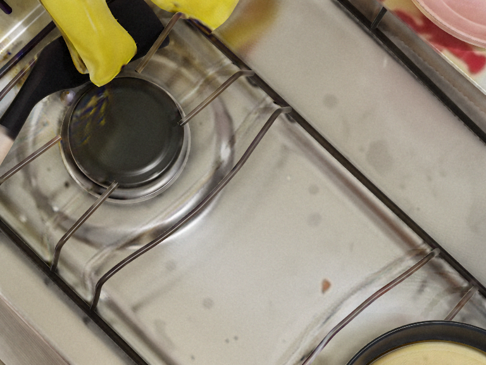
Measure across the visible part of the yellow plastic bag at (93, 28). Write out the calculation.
Real size ≈ 3.3 cm
Opposite edges: (66, 44), (114, 17)
Size in the image = sqrt((114 - 66)^2 + (44 - 17)^2) = 55 px
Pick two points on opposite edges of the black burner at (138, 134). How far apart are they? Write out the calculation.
Real size ≈ 7.1 cm
Opposite edges: (67, 134), (184, 134)
Size in the image = 184 - 67 = 117 px
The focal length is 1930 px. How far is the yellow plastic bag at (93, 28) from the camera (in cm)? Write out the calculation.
Distance = focal length * real size / size in the image = 1930 * 3.3 / 55 = 115.8 cm
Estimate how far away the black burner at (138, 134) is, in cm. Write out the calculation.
Distance = focal length * real size / size in the image = 1930 * 7.1 / 117 = 117.1 cm
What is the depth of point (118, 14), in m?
1.15
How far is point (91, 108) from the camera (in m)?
1.17
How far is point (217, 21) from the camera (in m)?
1.20
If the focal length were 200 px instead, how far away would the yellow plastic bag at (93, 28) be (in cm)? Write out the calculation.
Distance = focal length * real size / size in the image = 200 * 3.3 / 55 = 12.0 cm
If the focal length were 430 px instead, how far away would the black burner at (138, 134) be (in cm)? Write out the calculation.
Distance = focal length * real size / size in the image = 430 * 7.1 / 117 = 26.1 cm
